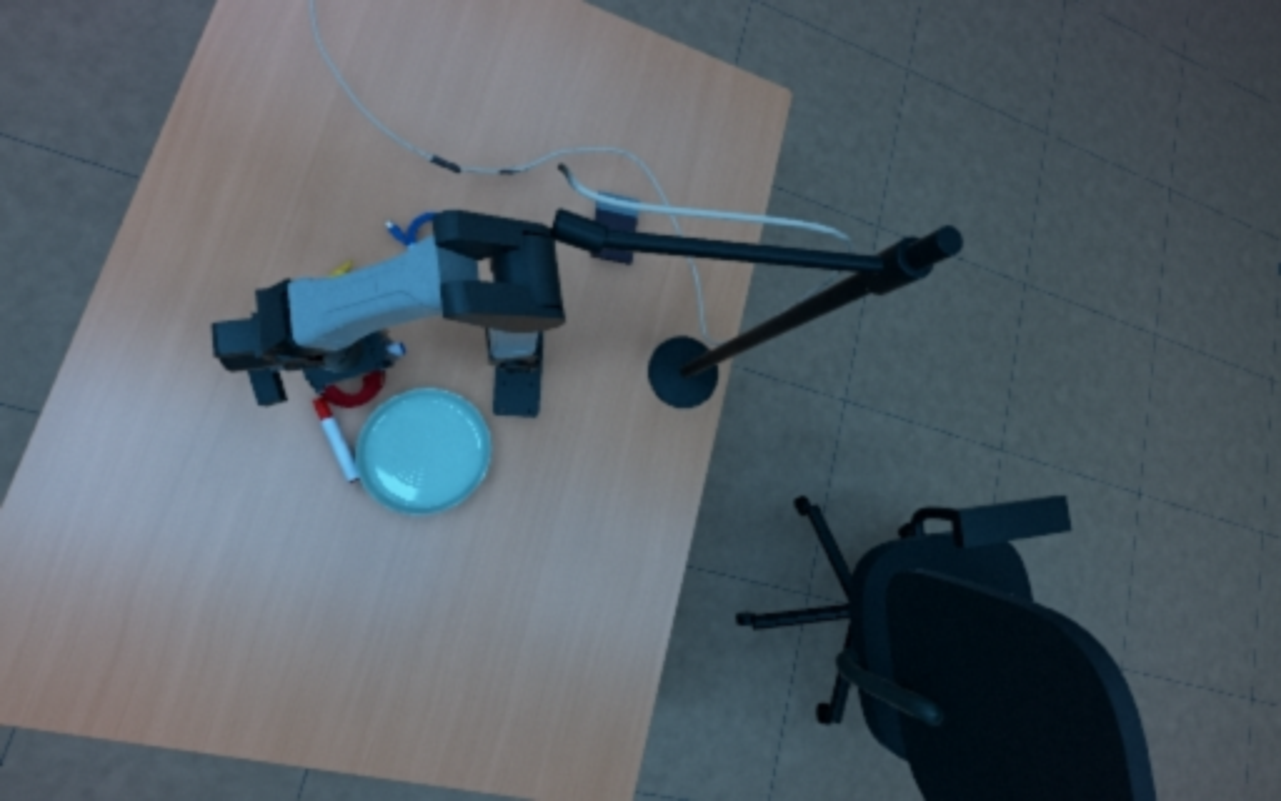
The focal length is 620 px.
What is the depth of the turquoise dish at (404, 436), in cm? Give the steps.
Physical size ≈ 18.5 cm
Edge pixels: (375, 500), (470, 405)
Size in pixels = √((470 - 375)² + (500 - 405)²) = 134 px
Distance from the camera = focal length × physical size / size in pixels = 620 × 18.5 / 134 = 85.6 cm
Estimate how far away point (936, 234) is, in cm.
43.7
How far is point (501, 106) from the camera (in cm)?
99.3
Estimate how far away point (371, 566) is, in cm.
87.0
